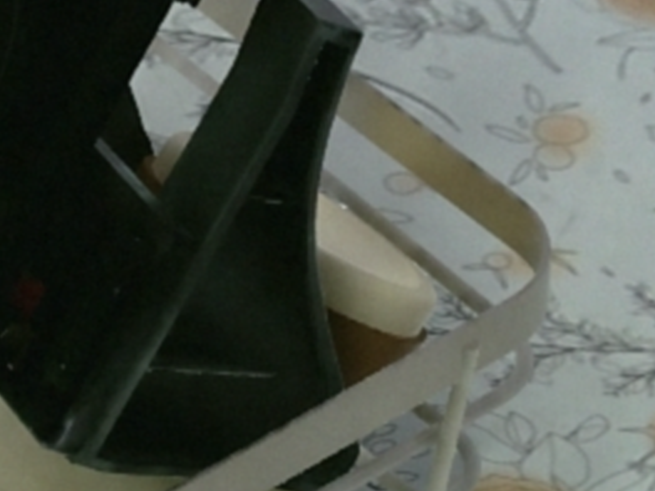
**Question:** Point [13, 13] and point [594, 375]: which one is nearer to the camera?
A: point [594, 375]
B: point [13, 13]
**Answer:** B

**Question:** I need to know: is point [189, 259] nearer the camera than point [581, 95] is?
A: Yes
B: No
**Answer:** A

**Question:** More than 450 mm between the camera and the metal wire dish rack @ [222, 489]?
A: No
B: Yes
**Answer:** B

